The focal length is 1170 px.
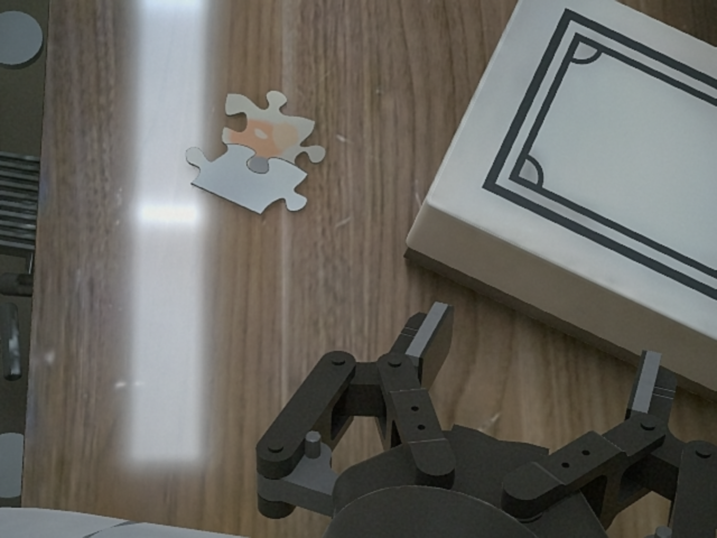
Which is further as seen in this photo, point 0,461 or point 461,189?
point 0,461

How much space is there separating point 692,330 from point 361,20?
0.220 m

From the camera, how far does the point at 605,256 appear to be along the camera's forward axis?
1.501ft

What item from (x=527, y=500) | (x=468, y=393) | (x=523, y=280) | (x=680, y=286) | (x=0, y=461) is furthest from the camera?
(x=0, y=461)

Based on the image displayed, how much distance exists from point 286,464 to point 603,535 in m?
0.095

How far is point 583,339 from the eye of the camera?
52.8cm

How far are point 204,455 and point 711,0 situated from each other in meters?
0.334

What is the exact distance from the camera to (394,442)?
14.97 inches

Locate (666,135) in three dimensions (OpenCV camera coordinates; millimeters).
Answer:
(124, -54, 474)

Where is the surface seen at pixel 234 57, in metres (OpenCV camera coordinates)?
(-0.058, -0.099, 0.552)

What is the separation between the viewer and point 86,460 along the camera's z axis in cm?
49.7

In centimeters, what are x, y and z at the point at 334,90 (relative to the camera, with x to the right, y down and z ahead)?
(-1.1, -8.4, 55.2)

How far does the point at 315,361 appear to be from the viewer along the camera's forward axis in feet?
1.699

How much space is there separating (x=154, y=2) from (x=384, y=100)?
4.66 inches

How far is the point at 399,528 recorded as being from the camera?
0.298m

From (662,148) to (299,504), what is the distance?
0.711ft

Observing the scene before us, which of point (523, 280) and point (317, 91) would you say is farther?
point (317, 91)

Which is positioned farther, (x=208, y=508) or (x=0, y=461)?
(x=0, y=461)

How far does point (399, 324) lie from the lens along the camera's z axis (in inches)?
20.71

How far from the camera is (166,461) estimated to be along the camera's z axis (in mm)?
500

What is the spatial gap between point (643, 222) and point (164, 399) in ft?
0.705

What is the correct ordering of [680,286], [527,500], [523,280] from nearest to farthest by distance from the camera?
[527,500] → [680,286] → [523,280]

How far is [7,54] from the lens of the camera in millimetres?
1116
